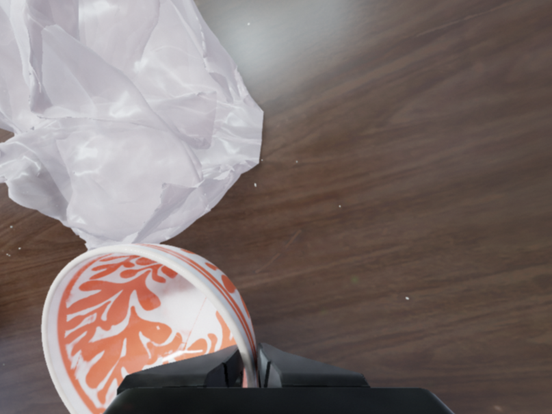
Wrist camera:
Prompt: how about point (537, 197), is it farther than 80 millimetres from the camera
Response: Yep

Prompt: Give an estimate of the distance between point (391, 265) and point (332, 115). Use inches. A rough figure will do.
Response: 5 inches

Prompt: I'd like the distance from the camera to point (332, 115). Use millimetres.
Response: 196 millimetres

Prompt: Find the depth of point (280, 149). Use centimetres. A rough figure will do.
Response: 20 centimetres

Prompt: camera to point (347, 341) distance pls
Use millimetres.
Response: 218 millimetres

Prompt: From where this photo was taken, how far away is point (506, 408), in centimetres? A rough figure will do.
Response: 21 centimetres

